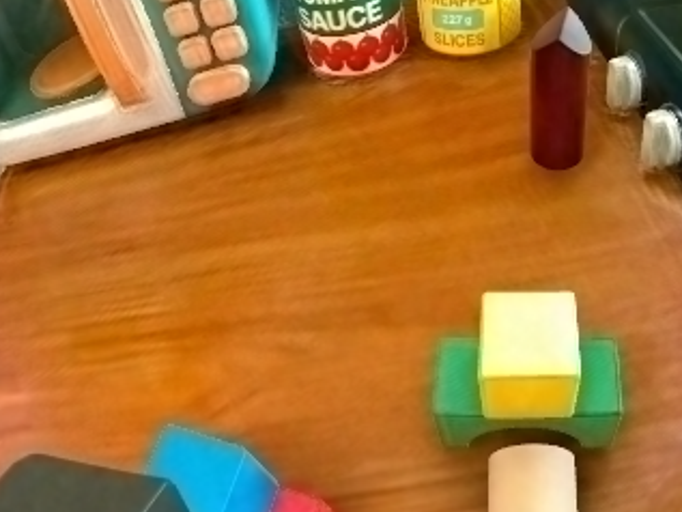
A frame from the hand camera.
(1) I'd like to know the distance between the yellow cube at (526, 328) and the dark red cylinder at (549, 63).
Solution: 12.9 cm.
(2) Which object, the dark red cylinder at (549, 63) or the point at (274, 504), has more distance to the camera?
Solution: The dark red cylinder at (549, 63).
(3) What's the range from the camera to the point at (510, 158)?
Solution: 31.1 cm.
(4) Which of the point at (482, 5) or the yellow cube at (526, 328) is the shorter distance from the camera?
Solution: The yellow cube at (526, 328).
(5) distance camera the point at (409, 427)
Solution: 23.5 cm.
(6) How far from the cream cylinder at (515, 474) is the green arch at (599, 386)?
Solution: 4.0 cm.
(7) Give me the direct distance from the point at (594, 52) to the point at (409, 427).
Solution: 25.7 cm.
